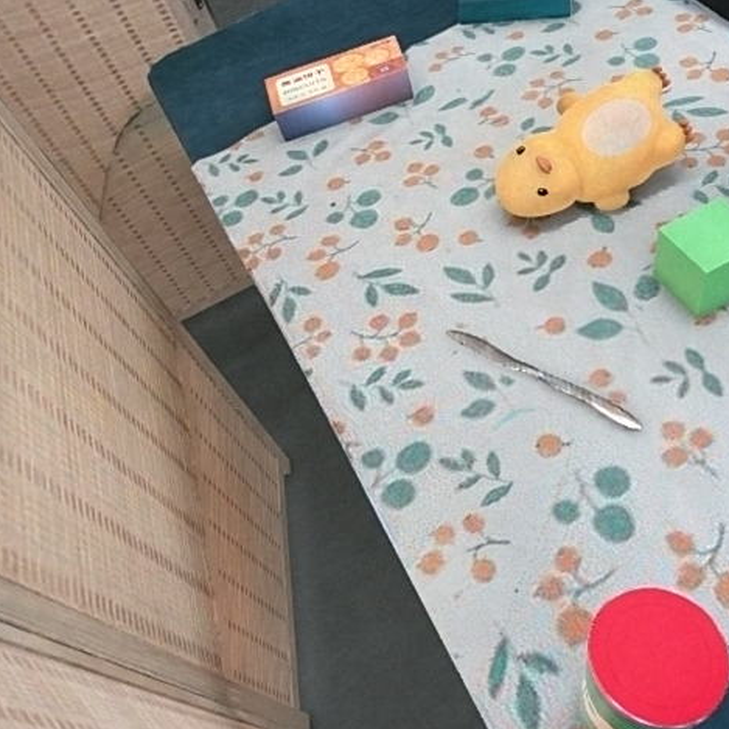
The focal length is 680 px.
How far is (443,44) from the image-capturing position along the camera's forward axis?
3.435ft

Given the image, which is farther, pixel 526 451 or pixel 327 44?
pixel 327 44

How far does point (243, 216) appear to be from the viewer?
0.937 meters

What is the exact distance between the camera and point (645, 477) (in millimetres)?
592

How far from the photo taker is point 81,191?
4.841ft

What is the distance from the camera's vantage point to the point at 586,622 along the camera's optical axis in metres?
0.541

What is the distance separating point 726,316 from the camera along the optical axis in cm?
65.8

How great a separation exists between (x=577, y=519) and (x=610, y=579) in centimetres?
5.5

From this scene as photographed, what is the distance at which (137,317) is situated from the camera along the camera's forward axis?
999mm

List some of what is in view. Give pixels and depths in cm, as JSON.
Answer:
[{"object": "cookie box", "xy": [362, 84], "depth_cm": 95.6}, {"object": "green cube", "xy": [712, 251], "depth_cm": 62.0}, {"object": "yellow plush toy", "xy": [586, 163], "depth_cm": 72.7}, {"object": "dark teal half-cylinder", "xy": [532, 5], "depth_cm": 100.1}, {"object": "silver table knife", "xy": [603, 404], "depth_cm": 63.3}]

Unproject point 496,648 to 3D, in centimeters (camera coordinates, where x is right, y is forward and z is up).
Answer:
(10.7, 54.8, -22.9)

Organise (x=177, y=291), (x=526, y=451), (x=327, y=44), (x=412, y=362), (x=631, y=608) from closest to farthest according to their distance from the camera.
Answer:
(x=631, y=608), (x=526, y=451), (x=412, y=362), (x=327, y=44), (x=177, y=291)

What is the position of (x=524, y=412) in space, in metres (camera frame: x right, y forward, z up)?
(0.156, 0.659, -0.047)

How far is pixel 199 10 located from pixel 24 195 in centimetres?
71.6

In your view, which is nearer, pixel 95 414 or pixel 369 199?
pixel 95 414

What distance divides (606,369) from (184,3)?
1105 millimetres

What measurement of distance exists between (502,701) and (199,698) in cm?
47.6

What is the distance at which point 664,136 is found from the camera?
71.7 cm
